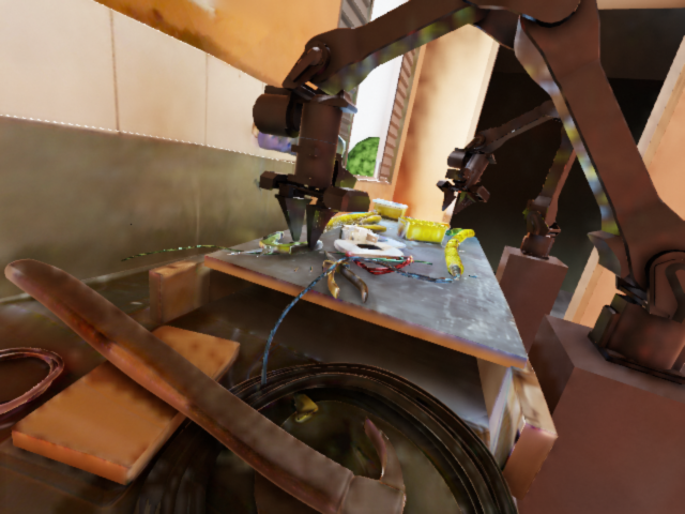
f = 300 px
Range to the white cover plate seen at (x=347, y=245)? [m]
0.523 metres.

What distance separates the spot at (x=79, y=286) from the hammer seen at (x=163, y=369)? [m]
0.168 metres.

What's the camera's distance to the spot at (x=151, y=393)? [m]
0.249 metres.

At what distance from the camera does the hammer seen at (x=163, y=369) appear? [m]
0.241 metres.

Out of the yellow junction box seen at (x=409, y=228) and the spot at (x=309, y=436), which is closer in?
The spot at (x=309, y=436).

